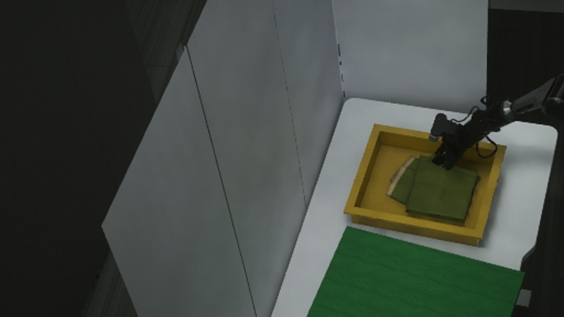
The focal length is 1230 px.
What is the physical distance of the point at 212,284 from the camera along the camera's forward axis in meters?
2.587

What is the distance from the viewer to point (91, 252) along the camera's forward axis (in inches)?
158.75

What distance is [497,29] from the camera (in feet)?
15.104

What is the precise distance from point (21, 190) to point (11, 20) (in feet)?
1.651

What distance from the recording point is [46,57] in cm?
352.1

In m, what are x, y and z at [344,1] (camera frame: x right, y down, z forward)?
(0.162, -0.410, 3.209)

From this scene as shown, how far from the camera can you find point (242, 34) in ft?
8.268

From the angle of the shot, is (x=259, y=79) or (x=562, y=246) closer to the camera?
(x=259, y=79)

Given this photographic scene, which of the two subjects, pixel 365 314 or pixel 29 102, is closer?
pixel 365 314

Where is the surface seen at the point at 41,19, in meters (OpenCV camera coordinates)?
(-0.677, -0.392, 3.455)

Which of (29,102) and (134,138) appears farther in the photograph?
(134,138)

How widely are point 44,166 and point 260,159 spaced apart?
1.052m

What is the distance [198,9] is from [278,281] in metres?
2.005

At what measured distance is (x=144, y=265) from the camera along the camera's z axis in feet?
7.228

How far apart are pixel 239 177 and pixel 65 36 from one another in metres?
1.179

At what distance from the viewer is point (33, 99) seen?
137.01 inches

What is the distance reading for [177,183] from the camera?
7.528 feet

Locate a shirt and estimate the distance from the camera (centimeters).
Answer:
(419, 184), 322.9 centimeters
